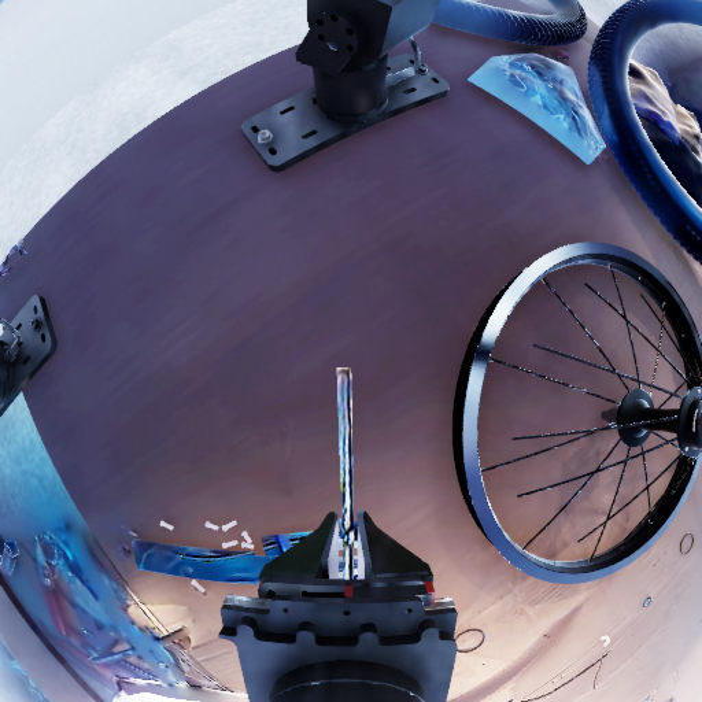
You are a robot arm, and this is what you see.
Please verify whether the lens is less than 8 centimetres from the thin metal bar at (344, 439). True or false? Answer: False
